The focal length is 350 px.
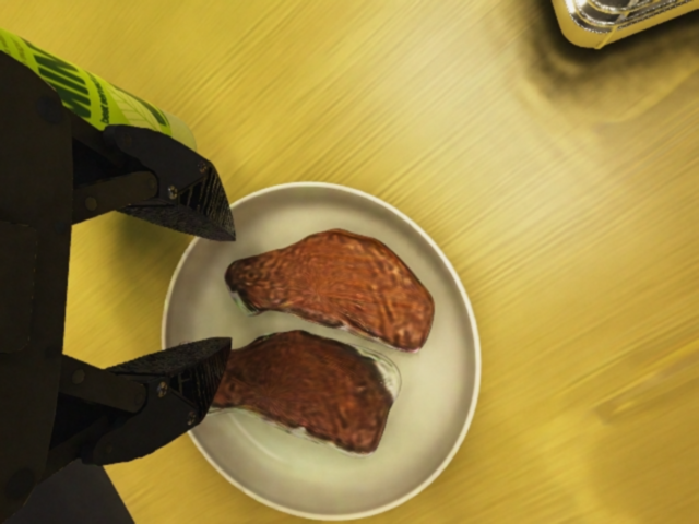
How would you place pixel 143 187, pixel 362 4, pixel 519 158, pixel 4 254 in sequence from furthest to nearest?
pixel 362 4 > pixel 519 158 > pixel 143 187 > pixel 4 254

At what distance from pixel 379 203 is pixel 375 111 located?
7.5 centimetres

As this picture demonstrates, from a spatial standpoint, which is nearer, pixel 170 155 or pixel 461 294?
pixel 170 155

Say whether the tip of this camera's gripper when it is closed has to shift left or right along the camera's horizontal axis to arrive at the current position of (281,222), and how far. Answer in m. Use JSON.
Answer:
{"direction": "right", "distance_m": 0.020}

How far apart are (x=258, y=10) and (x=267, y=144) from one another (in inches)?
3.82

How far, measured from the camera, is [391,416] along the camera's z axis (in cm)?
23.3

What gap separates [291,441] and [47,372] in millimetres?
217

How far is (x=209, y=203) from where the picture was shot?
0.492 ft

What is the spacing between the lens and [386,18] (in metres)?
0.23

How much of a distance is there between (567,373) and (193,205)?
0.22 metres

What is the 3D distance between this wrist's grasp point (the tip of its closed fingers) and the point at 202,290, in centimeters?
7.4

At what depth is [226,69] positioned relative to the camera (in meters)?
0.26

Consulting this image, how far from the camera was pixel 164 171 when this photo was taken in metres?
0.12

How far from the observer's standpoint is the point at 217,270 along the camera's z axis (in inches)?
10.15

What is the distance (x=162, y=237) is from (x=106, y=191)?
20.3 centimetres

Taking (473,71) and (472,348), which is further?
(473,71)

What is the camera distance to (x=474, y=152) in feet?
0.71

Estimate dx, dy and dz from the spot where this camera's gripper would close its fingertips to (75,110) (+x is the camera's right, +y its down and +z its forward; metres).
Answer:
(-0.070, -0.092, -0.021)

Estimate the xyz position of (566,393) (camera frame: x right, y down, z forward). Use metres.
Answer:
(0.130, 0.079, 0.209)

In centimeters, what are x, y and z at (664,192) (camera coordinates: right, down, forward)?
(17.5, -3.9, 19.3)

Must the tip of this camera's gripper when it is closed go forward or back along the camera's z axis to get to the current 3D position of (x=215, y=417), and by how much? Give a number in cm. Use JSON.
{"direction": "forward", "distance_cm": 5.8}

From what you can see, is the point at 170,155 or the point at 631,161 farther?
the point at 631,161

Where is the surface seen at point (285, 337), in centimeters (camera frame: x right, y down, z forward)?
(-4.5, 5.3, 24.4)

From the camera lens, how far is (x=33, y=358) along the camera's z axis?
0.06 meters

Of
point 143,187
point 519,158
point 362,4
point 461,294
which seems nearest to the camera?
point 143,187

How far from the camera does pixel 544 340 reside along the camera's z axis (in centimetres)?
21.1

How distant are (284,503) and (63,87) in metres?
0.27
